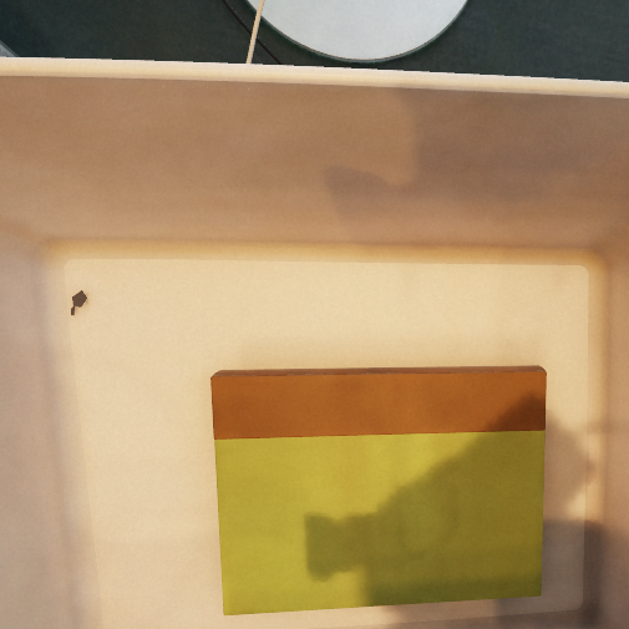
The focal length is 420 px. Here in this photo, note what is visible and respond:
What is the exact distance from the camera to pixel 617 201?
0.185 meters

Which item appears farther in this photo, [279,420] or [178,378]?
[178,378]

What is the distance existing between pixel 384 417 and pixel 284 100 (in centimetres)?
15.9

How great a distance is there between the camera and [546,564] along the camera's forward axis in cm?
23.7

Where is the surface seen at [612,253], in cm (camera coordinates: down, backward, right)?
(-4.0, -23.6, 19.0)

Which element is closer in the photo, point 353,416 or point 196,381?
point 353,416

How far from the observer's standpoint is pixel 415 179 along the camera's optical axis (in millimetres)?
192

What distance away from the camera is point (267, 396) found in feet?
0.835

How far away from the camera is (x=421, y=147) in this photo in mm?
167

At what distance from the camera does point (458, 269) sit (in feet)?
0.901

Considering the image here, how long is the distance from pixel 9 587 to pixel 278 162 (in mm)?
270

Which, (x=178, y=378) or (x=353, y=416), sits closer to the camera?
(x=353, y=416)

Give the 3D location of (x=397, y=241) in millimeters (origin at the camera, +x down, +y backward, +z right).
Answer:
(-42, -269, 57)

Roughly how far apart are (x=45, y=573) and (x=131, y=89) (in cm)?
27.6

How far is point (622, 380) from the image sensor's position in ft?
0.716

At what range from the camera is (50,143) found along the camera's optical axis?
0.646ft

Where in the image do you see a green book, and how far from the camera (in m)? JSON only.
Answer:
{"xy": [350, 506], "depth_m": 0.237}

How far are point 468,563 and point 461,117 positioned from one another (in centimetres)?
23.2
